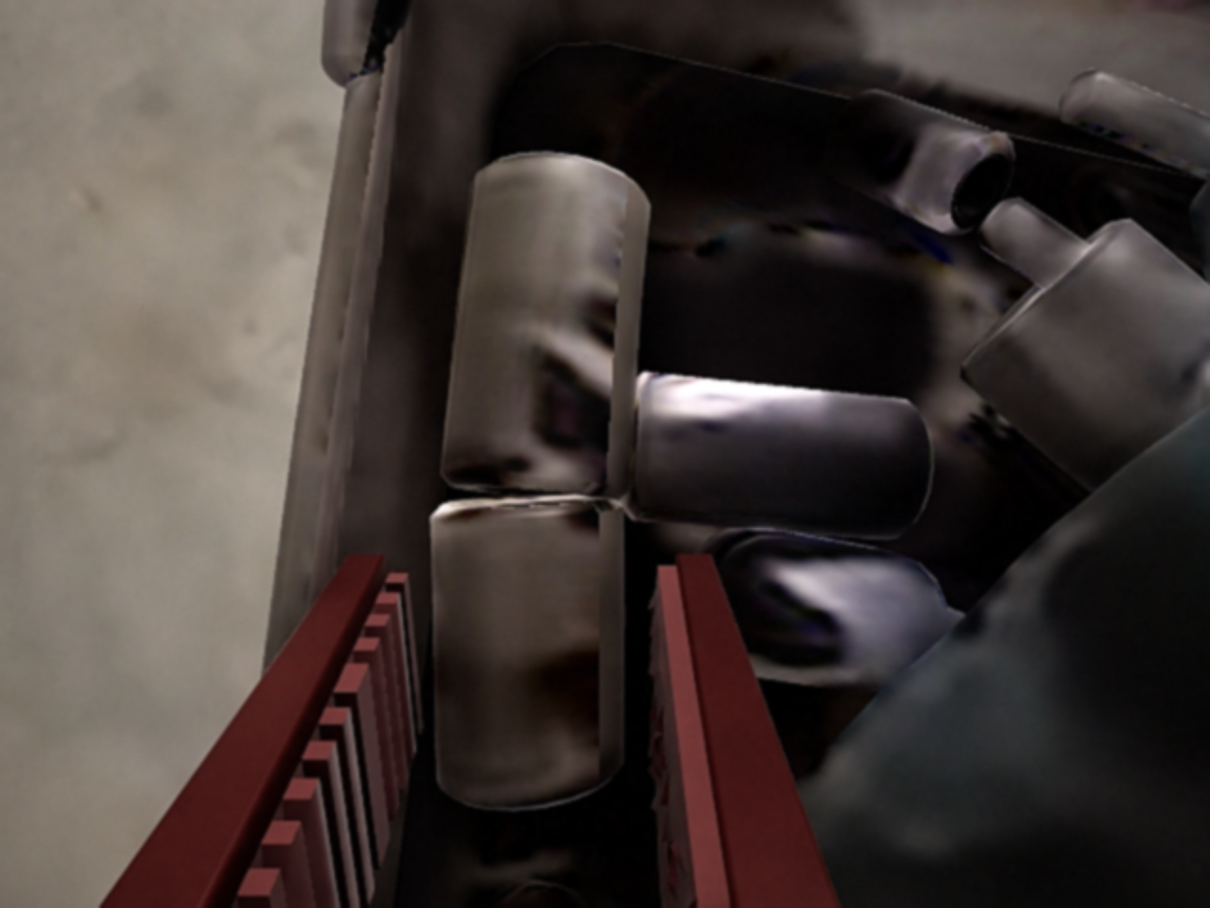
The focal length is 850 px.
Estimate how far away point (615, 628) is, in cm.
9.4
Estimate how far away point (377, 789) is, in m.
0.08
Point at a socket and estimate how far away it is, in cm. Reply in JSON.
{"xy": [501, 593], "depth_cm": 8.8}
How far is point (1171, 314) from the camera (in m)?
0.09
